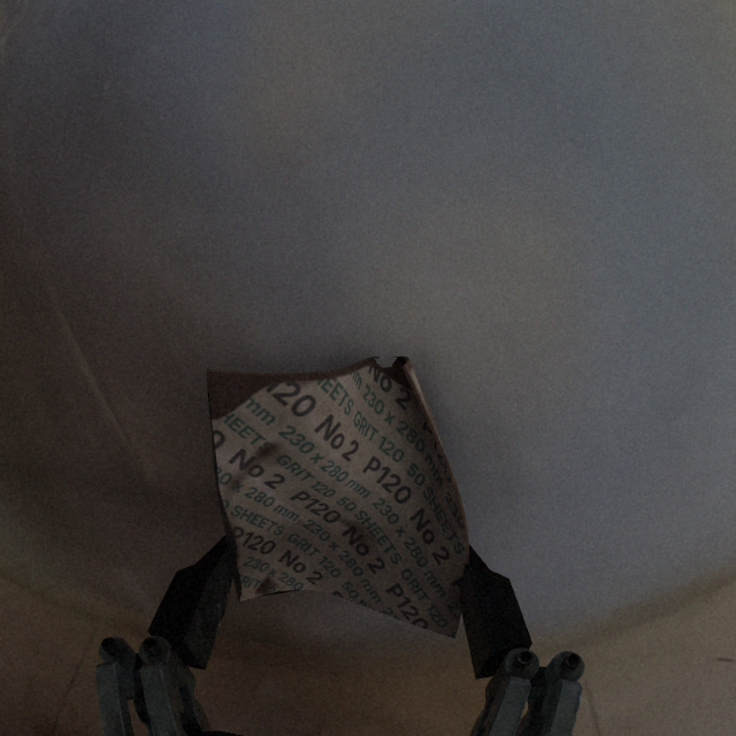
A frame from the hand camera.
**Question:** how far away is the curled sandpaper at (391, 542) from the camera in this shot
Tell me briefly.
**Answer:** Estimated at 0.130 metres.

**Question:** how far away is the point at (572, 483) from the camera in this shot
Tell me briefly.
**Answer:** Estimated at 0.152 metres.

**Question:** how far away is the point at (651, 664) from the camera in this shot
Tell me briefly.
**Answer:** Estimated at 0.165 metres.

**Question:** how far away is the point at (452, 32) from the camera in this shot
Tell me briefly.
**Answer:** Estimated at 0.080 metres.

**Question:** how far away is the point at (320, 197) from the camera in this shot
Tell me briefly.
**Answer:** Estimated at 0.104 metres.

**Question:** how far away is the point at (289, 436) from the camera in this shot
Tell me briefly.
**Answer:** Estimated at 0.107 metres.

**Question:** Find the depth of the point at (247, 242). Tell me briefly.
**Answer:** Looks like 0.109 metres.

